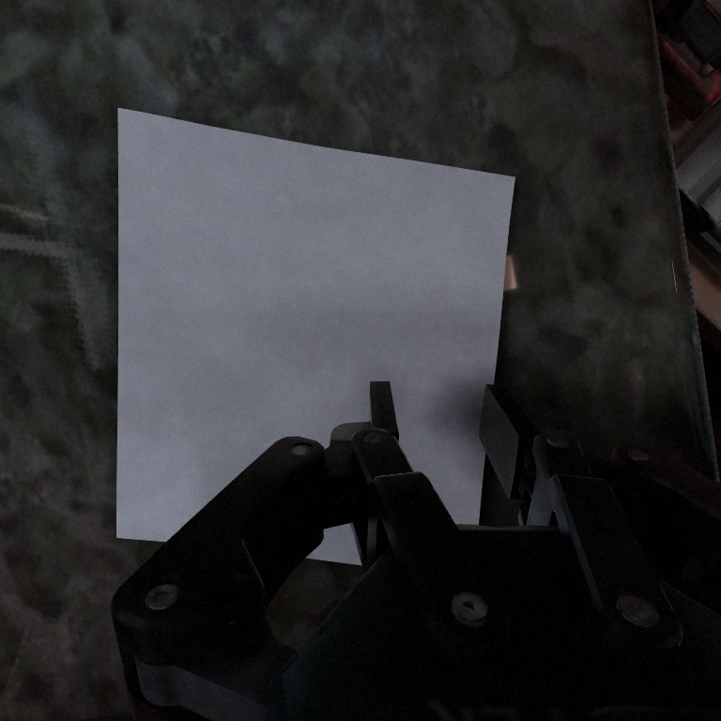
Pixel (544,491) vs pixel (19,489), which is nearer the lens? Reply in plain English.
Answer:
Pixel (544,491) is nearer.
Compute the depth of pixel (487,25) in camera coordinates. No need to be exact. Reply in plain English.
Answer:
About 18 centimeters from the camera.
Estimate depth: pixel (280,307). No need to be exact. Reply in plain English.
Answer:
I'd say 19 centimeters.
